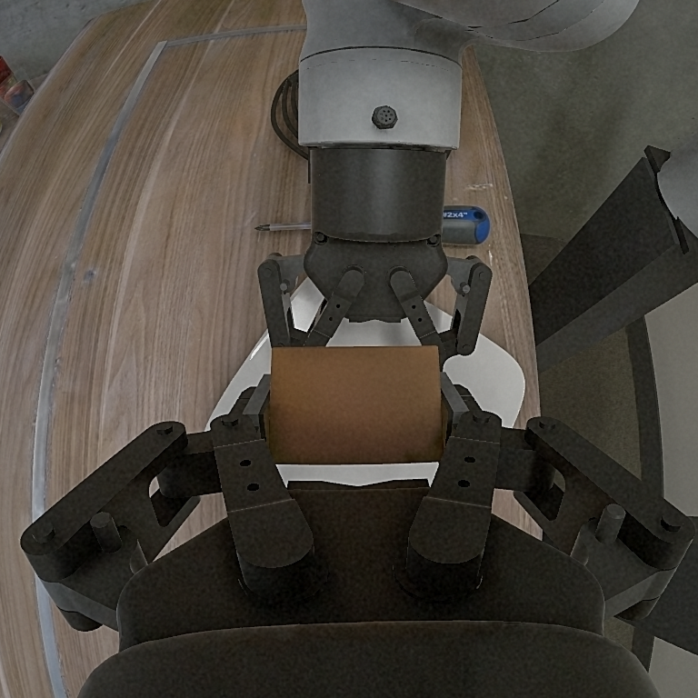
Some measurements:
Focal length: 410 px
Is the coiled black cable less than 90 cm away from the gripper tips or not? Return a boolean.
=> true
